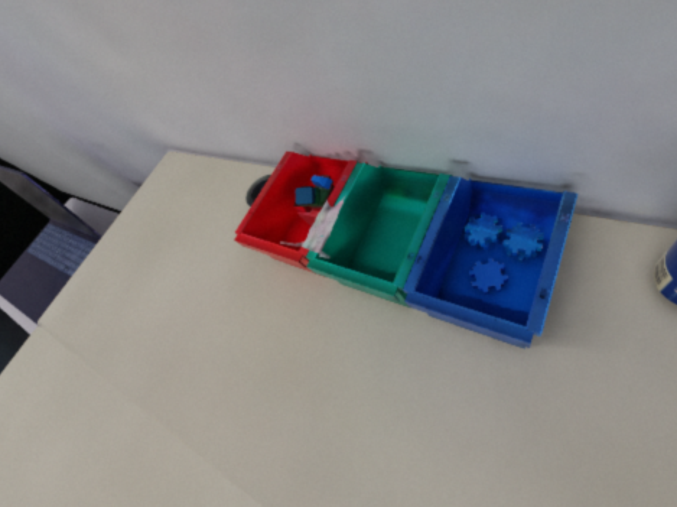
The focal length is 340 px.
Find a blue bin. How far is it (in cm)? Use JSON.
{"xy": [533, 283], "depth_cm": 35.9}
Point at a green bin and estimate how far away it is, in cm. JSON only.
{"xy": [391, 215], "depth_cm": 46.1}
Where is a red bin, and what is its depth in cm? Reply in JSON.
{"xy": [279, 226], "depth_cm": 49.2}
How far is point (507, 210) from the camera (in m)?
0.40
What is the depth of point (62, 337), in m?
0.57
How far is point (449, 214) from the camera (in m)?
0.36
